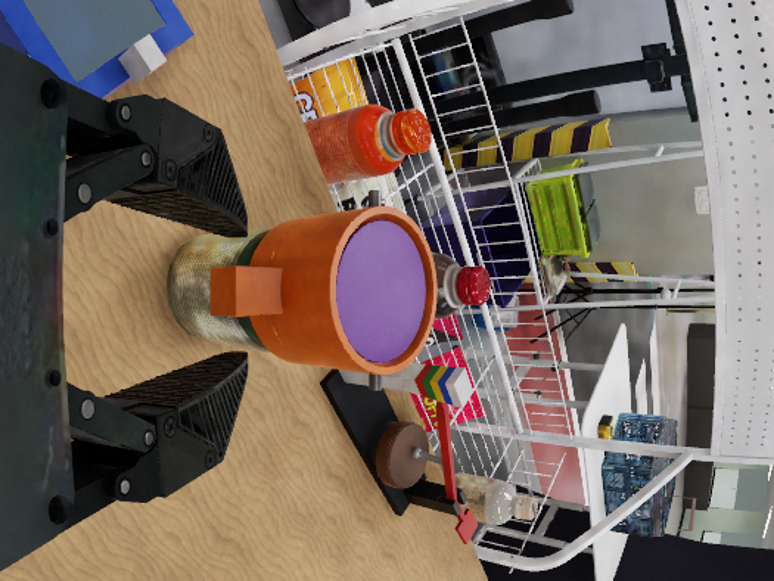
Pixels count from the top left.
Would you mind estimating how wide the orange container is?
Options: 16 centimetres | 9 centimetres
9 centimetres
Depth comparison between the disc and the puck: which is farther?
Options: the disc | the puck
the puck
